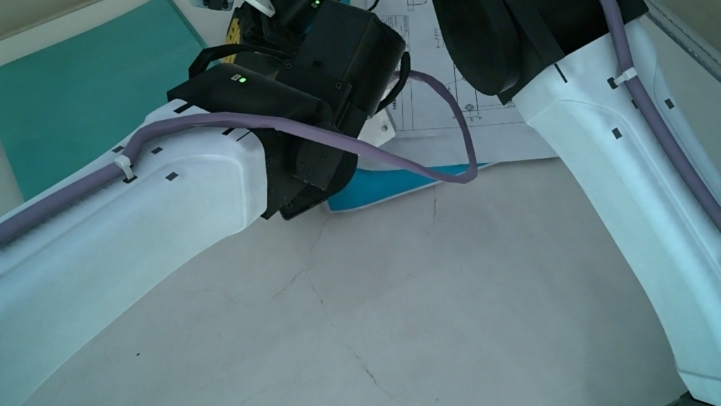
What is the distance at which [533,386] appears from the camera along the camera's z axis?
454 millimetres

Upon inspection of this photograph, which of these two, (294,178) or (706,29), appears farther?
(706,29)

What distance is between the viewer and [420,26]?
659 mm

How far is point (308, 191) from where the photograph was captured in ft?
1.271

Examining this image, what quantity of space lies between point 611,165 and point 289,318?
0.307m

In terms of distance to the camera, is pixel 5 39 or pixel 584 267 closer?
pixel 584 267

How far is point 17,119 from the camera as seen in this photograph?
63.7 centimetres

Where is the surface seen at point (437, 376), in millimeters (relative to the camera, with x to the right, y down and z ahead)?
(62, 139, 466)

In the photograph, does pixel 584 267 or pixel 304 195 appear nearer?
pixel 304 195

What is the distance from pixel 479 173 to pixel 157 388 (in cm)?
34.5

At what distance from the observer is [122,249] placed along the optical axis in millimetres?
242

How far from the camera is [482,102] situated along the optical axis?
1.957 feet

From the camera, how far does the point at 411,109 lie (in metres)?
0.602

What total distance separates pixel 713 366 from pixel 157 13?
2.218 ft

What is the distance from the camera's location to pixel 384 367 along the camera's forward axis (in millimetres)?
475

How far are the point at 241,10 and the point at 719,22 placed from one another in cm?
51.8

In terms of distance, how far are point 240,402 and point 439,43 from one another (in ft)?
1.379

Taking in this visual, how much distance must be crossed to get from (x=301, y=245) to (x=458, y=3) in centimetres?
29.5

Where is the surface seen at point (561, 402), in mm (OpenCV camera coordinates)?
(154, 152, 446)

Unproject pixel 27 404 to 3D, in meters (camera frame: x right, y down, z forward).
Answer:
(-0.282, 0.171, 0.495)

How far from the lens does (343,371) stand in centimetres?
47.7

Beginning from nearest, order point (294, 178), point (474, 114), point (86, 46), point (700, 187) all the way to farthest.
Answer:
point (700, 187)
point (294, 178)
point (474, 114)
point (86, 46)

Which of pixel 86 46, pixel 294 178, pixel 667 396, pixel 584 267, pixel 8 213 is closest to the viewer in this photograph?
pixel 8 213
